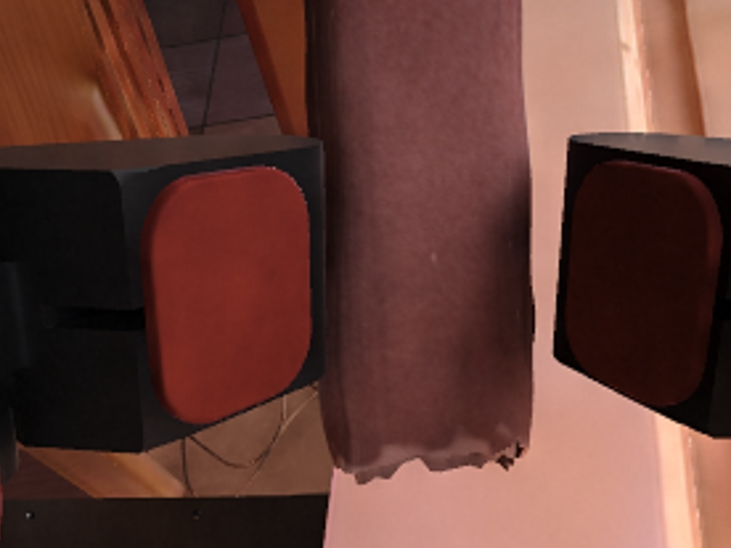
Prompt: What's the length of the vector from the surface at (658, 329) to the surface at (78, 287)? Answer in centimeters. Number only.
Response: 8.0

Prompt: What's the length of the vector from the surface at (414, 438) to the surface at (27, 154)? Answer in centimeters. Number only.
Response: 7.4

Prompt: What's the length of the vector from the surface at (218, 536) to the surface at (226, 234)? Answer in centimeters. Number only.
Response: 85.9

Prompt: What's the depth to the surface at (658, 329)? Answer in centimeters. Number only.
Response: 12.8

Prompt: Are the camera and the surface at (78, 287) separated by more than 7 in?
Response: No.

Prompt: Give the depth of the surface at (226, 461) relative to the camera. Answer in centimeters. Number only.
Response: 145.1

